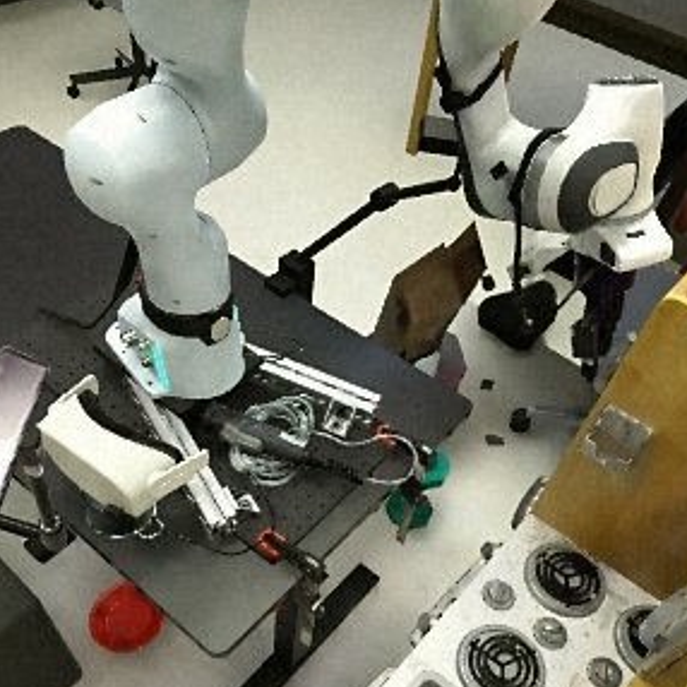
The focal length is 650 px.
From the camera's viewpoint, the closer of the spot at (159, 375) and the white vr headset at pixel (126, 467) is the white vr headset at pixel (126, 467).
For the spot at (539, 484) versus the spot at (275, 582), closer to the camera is the spot at (275, 582).
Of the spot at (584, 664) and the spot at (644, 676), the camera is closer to the spot at (644, 676).
